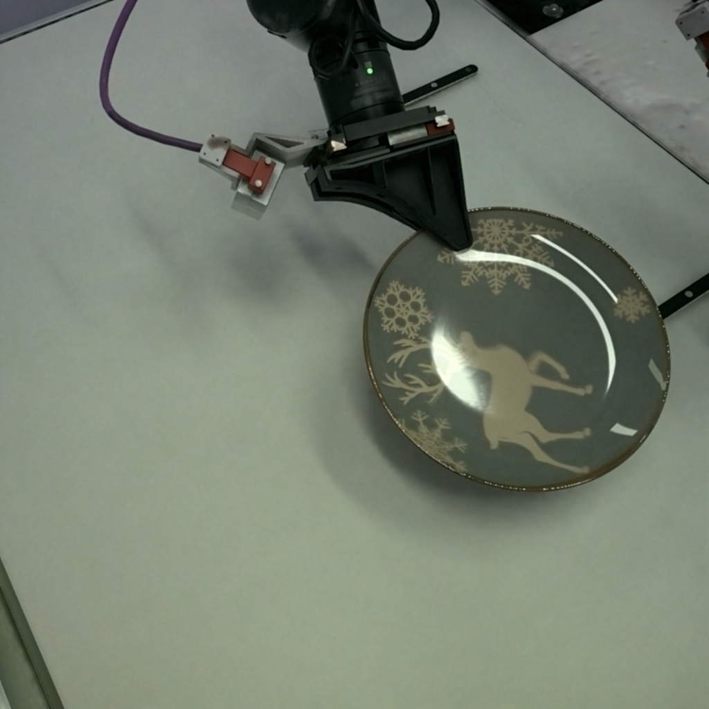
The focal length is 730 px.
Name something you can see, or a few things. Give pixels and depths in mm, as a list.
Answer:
- grey plate [487, 388]: 508 mm

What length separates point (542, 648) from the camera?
49.3cm

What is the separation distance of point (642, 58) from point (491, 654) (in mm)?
647

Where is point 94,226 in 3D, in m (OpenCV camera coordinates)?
(-0.247, -0.121, 0.691)

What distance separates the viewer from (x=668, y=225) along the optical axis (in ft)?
2.23

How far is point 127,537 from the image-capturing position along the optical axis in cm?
53.7

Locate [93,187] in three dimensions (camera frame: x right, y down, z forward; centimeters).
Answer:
(-25.7, -16.4, 71.6)

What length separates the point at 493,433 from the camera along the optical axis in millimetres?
494

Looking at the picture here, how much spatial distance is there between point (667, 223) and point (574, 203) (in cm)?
8.7

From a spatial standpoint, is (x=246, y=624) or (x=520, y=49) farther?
(x=520, y=49)

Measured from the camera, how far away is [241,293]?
2.126 feet

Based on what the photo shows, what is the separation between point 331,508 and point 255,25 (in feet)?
1.93

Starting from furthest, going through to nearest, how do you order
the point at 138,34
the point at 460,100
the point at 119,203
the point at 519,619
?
the point at 138,34 → the point at 460,100 → the point at 119,203 → the point at 519,619

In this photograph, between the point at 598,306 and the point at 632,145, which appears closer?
the point at 598,306

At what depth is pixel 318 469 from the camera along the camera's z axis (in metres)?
0.56

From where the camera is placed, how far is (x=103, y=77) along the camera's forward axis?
0.50m

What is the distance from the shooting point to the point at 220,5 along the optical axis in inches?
33.98

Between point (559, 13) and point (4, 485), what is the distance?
751 millimetres
